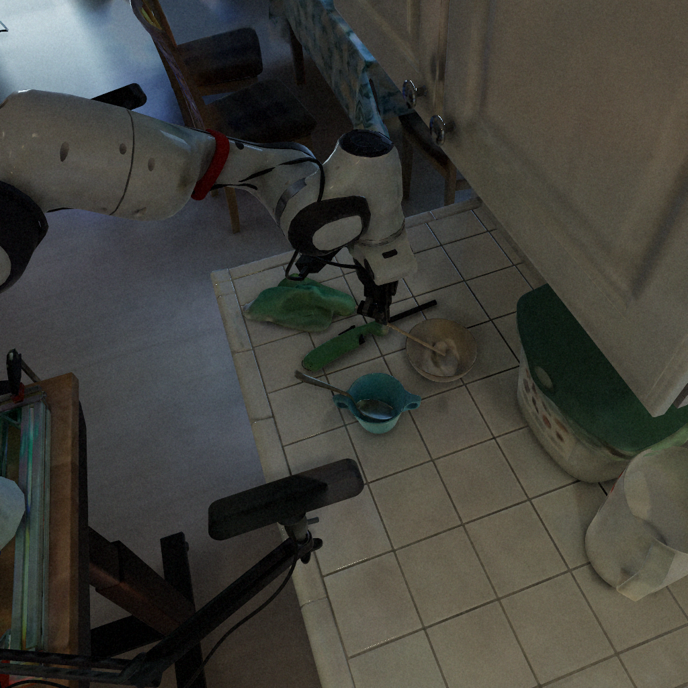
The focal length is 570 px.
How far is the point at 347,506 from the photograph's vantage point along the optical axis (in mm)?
891

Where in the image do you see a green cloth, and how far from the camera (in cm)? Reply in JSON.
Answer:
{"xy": [312, 300], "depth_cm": 112.2}

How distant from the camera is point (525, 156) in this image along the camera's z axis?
1.559ft

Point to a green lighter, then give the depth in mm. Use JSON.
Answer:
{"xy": [353, 335], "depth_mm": 1066}

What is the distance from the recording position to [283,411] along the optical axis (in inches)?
39.49

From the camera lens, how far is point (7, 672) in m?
0.663

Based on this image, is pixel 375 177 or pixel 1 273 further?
pixel 375 177

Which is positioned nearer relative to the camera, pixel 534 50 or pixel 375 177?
pixel 534 50

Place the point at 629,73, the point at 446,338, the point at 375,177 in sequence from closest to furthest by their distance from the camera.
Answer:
the point at 629,73 → the point at 375,177 → the point at 446,338

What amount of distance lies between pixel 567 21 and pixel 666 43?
90 mm

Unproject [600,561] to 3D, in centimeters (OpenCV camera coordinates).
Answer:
(35.1, 29.7, 77.5)

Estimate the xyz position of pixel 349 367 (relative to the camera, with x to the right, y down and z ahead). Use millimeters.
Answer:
(9, 44, 1049)

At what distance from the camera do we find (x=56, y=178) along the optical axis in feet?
1.732

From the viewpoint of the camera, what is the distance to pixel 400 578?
82.1cm

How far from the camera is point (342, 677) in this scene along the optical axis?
29.56 inches

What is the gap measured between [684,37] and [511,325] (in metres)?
0.805

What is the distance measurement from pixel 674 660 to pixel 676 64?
0.749 m

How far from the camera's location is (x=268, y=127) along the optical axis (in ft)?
7.804

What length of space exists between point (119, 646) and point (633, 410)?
1457mm
